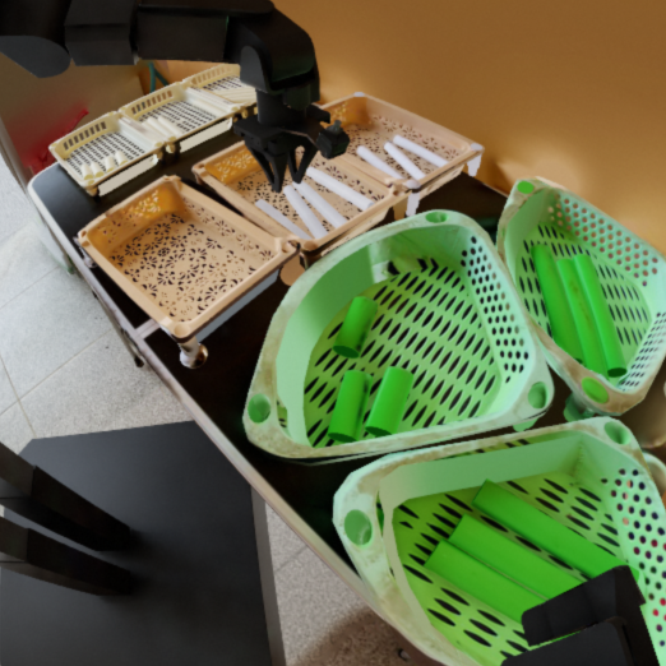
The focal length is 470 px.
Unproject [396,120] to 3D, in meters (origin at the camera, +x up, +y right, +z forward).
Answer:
(0.392, 0.117, 0.796)

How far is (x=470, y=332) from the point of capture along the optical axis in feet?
1.775

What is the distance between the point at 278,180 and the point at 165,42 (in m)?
0.221

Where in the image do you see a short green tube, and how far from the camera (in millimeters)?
(393, 385), 476 millimeters

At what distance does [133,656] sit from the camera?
67.3 centimetres

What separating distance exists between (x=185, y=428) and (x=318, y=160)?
2.037ft

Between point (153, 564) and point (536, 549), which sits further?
point (153, 564)

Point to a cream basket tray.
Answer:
(84,146)

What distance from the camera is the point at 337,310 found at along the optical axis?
1.844 feet

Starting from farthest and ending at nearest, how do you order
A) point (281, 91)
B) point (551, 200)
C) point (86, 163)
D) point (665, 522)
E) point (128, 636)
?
point (86, 163), point (128, 636), point (551, 200), point (281, 91), point (665, 522)

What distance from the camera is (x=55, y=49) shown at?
390 millimetres

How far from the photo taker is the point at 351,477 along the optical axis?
0.386 metres

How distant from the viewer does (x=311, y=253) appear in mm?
557

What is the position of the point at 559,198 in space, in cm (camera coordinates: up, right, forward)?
(20.7, 34.6, 63.7)

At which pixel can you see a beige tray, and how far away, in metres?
(204, 253), 0.636 metres

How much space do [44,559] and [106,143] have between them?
80.7 cm

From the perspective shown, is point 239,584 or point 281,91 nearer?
point 281,91

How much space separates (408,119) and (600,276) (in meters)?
0.429

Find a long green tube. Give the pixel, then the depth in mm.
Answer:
(462, 565), 363 mm

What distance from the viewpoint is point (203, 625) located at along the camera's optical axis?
71.9cm

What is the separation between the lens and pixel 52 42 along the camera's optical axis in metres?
0.377
